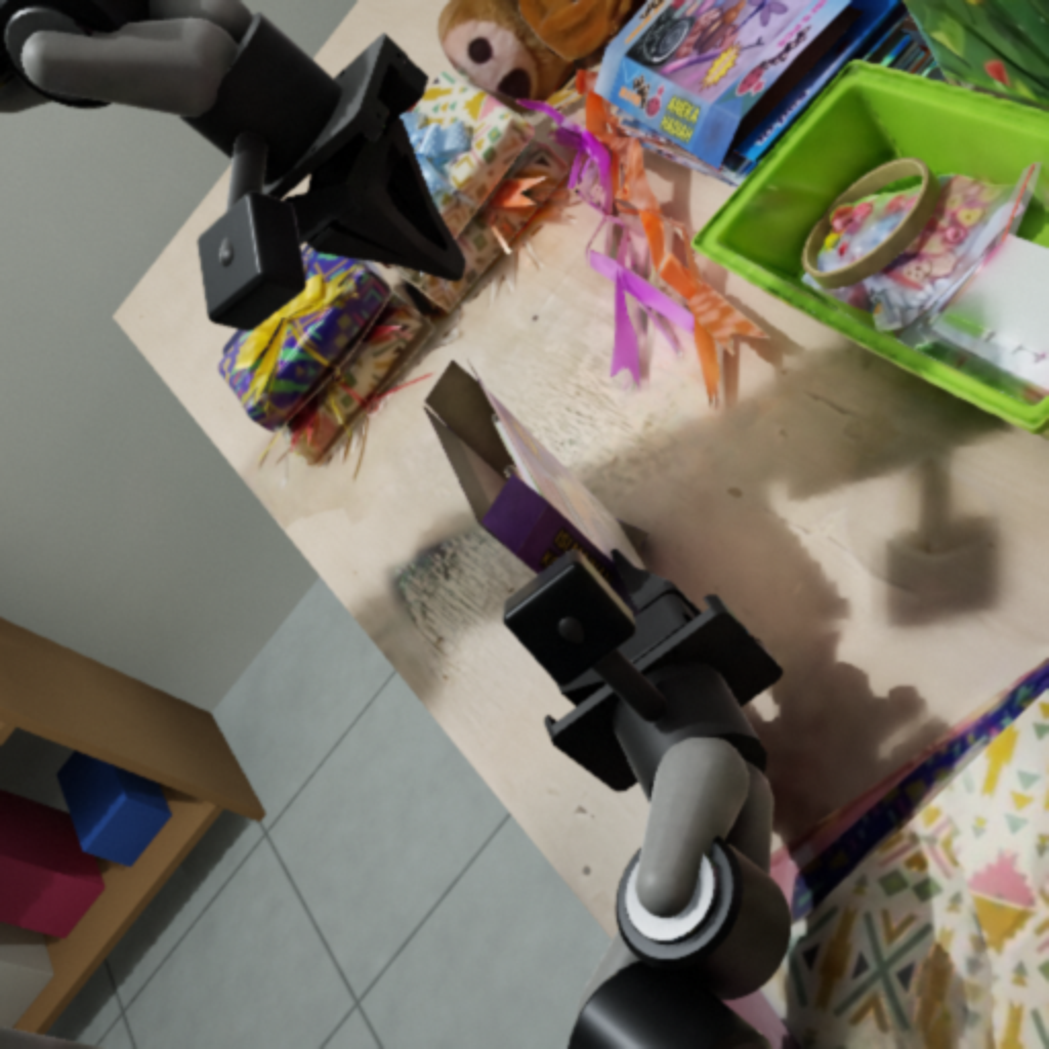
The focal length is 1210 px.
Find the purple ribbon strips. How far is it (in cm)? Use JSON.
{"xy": [623, 349], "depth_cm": 80.1}
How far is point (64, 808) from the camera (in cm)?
225.9
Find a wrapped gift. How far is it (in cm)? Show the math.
Location: (375, 349)
Edges: (309, 461), (423, 317)
Apparent span = sqrt((423 - 309)**2 + (461 - 317)**2) = 184 px
Real span ~ 15.0 cm
Distance from the camera = focal length * real span / apparent span = 1210 * 15.0 / 184 = 98.6 cm
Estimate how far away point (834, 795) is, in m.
0.579
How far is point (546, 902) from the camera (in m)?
1.644
